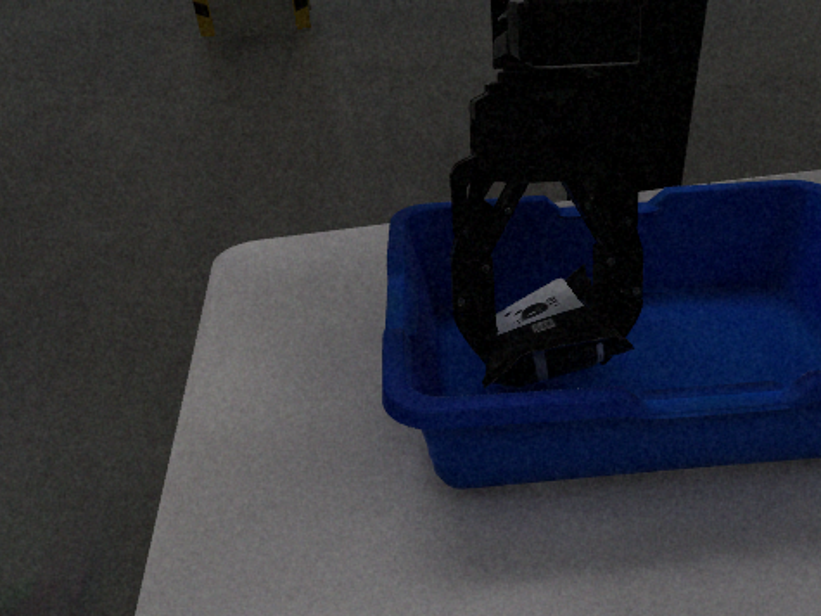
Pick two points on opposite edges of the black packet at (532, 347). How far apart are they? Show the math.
Actual span ≈ 7.4 cm
Edges: (485, 374), (596, 313)
Span in the image = sqrt((596 - 485)^2 + (374 - 313)^2) = 127 px
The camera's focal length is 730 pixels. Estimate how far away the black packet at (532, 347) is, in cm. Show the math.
Depth = focal length * actual span / span in the image = 730 * 7.4 / 127 = 42.5 cm
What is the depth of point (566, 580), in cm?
35.4
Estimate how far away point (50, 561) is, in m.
1.34
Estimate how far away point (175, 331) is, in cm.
195.7
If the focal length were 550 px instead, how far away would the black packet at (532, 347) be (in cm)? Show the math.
Depth = focal length * actual span / span in the image = 550 * 7.4 / 127 = 32.0 cm
